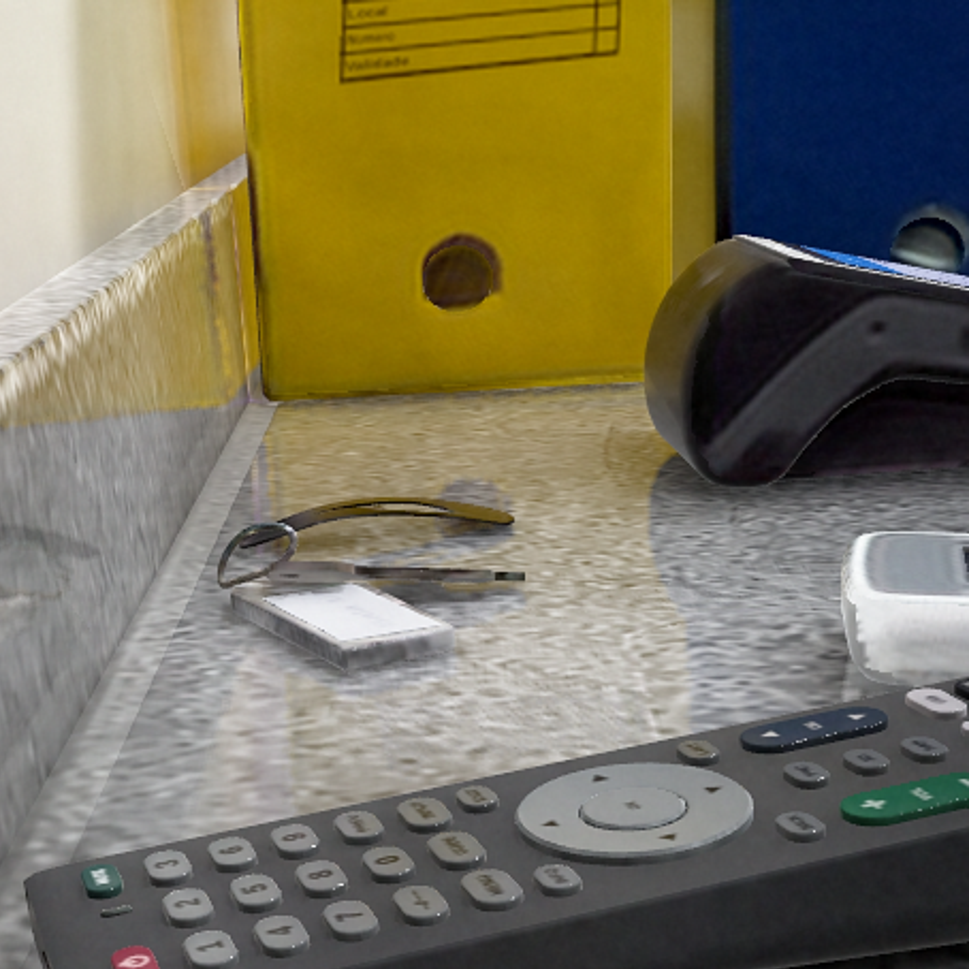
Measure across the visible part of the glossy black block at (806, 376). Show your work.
Actual size ~ 6.2 cm
Edge pixels: (806, 247), (806, 480)
Size in pixels = 480 - 247 = 233 px
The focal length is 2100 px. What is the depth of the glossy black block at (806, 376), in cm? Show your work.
Depth = focal length * actual size / size in pixels = 2100 * 6.2 / 233 = 55.9 cm
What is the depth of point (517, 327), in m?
0.71
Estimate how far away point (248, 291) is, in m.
0.76
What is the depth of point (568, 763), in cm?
30.4
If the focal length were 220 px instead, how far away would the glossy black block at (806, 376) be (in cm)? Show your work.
Depth = focal length * actual size / size in pixels = 220 * 6.2 / 233 = 5.9 cm
